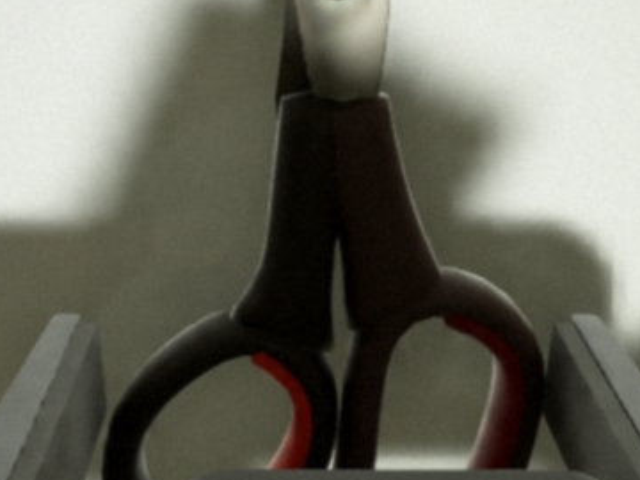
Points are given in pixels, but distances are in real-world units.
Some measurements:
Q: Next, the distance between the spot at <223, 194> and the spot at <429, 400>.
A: Estimated: 0.071 m.
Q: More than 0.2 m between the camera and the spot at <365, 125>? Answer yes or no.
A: no
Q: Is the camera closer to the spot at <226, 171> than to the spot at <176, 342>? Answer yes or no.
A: no
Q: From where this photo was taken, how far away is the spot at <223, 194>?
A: It's 0.187 m away.
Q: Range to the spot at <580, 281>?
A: About 0.196 m.
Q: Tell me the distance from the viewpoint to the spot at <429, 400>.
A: About 0.206 m.
